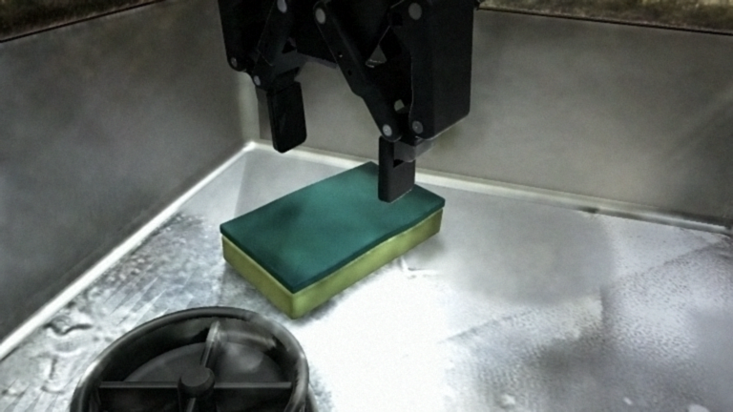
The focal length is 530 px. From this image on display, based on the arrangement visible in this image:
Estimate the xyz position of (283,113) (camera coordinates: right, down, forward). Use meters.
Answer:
(-0.047, -0.053, 0.303)

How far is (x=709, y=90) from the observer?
0.343m

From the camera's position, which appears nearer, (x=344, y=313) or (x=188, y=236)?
(x=344, y=313)

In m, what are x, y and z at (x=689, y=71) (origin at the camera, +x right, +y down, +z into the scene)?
(0.208, -0.087, 0.341)

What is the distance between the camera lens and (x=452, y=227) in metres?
0.368

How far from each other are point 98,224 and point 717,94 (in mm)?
390

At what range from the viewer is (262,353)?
24.2 centimetres

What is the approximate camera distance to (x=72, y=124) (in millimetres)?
273

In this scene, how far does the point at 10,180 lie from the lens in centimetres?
24.4

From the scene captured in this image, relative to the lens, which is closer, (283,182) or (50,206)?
(50,206)

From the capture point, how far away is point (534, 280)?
32.3 centimetres

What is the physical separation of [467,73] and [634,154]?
0.695 ft

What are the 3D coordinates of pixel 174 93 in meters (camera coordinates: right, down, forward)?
(-0.128, -0.075, 0.354)

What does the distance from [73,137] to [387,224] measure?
17.6 cm

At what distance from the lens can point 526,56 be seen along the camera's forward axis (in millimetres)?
366

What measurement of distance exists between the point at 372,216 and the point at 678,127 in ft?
0.715

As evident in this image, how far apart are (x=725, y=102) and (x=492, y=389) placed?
0.817ft

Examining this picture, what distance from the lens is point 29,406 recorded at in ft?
0.748

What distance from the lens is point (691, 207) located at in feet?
1.240

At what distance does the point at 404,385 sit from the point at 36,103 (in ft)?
0.720

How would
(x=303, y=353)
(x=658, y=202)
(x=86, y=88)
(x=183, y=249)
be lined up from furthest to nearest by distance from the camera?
(x=658, y=202), (x=183, y=249), (x=86, y=88), (x=303, y=353)

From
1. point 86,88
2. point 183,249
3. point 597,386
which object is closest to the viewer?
point 597,386

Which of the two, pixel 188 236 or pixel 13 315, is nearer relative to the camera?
pixel 13 315
